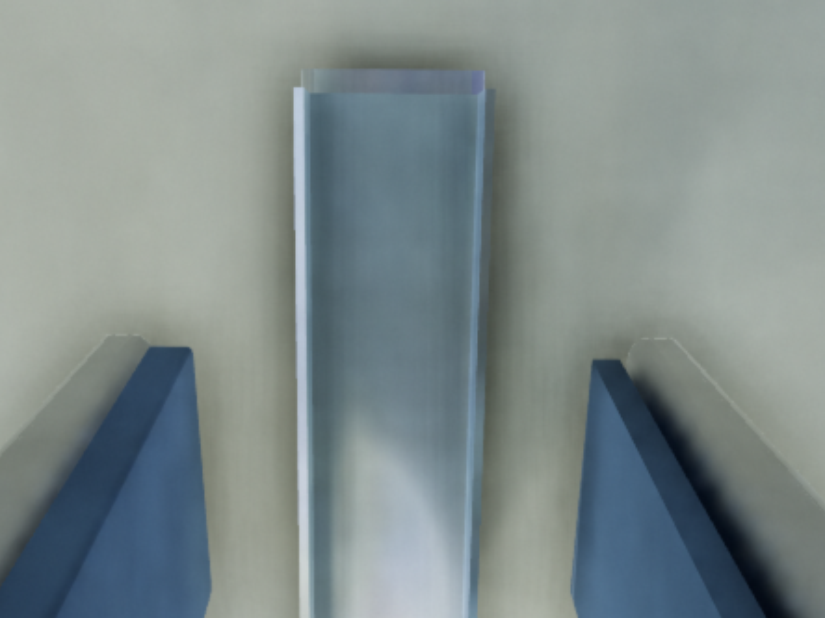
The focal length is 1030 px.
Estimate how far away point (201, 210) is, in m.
0.09
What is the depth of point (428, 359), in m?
0.07
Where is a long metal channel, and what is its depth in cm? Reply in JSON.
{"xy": [379, 186], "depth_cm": 7.1}
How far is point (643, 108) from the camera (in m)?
0.08
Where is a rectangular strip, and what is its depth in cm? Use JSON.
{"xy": [400, 77], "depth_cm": 7.0}
